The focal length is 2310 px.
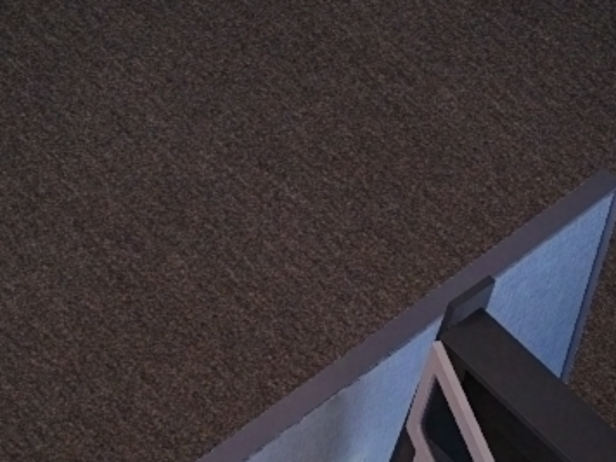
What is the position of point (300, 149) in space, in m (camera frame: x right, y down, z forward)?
(-0.013, -0.133, 3.769)

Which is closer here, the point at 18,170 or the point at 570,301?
the point at 570,301

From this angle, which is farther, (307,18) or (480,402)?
(307,18)

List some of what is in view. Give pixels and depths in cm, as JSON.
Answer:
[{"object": "microwave door", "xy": [440, 421], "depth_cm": 229.5}]

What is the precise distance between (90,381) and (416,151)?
0.720 meters

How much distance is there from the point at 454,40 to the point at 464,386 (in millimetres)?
1657

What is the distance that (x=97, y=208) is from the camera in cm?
363.3

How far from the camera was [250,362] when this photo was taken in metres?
3.488

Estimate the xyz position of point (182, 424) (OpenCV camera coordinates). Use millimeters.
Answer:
(-185, 286, 3400)

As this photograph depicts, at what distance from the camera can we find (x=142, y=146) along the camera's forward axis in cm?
372.6

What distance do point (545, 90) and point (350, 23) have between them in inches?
13.91

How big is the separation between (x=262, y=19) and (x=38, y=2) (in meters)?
0.379

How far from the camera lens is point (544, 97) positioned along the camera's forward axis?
154.31 inches

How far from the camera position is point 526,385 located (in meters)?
2.252

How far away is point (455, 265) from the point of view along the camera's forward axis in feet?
12.018

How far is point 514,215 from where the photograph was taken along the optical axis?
3.746 m

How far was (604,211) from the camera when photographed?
2775 mm

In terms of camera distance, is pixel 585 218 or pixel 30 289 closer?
pixel 585 218
